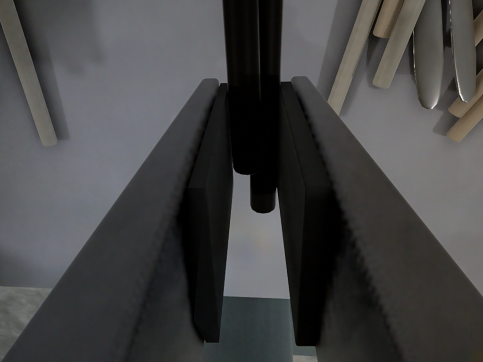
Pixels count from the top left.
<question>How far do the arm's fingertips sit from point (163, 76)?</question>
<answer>9.5 centimetres.</answer>
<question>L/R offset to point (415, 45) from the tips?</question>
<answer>Right: 6.5 centimetres.</answer>
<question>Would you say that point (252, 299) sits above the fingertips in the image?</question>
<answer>No.</answer>
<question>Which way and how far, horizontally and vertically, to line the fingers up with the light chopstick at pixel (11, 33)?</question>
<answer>Left: 10.4 centimetres, up: 1.6 centimetres.</answer>
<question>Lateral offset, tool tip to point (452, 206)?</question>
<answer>Right: 11.1 centimetres.</answer>
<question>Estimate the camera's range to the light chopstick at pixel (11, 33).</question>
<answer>15.4 centimetres.</answer>
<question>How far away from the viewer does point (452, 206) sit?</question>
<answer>20.0 centimetres.</answer>
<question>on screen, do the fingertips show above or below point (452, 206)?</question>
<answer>Above.</answer>
